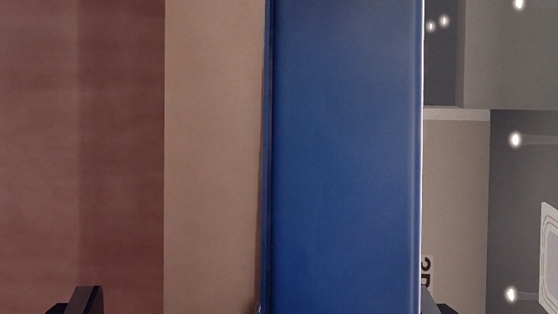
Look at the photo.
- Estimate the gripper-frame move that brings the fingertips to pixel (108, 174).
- Using the gripper's own axes, the move from the fingertips to pixel (108, 174) is 0.113 m to the left, 0.086 m down and 0.379 m forward.
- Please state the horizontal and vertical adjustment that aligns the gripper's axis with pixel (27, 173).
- Go 0.183 m to the left and 0.088 m down.
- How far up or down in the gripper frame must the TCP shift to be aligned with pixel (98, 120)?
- The gripper should go 0.042 m down.
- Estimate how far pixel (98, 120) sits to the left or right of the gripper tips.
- Maybe 0.121 m to the left.
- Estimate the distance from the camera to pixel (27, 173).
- About 0.611 m from the camera.
